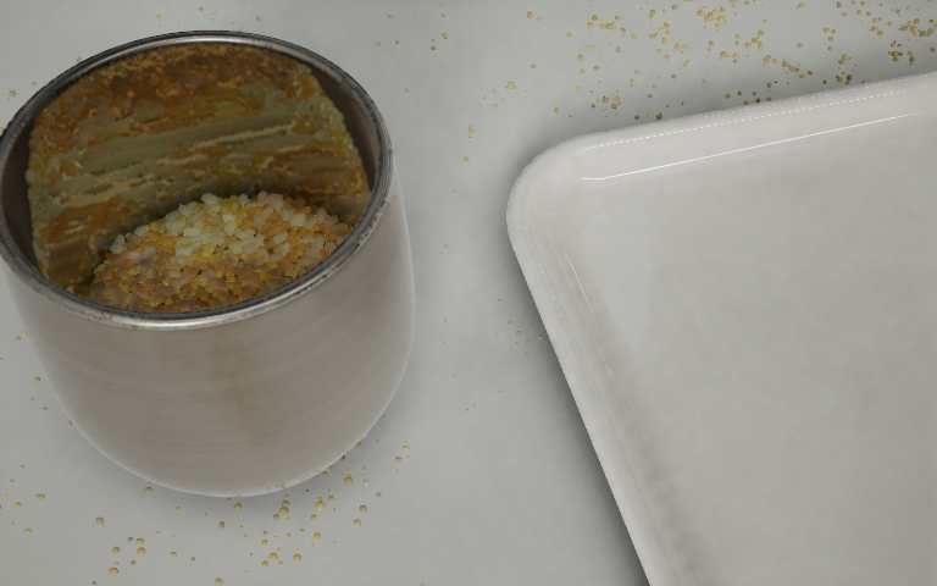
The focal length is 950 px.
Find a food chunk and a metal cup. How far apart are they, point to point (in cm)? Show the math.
Food chunk: pixel (223, 219), depth: about 20.5 cm
Metal cup: pixel (278, 120), depth: about 19.3 cm
Offset across the image: about 2.4 cm
Depth offset = 20.5 - 19.3 = 1.2 cm
Straight-line distance = sqrt(offset across the image^2 + depth offset^2) = sqrt(2.4^2 + 1.2^2) = 2.7 cm
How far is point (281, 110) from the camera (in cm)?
19.1
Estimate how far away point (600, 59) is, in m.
0.295
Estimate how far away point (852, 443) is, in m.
0.218
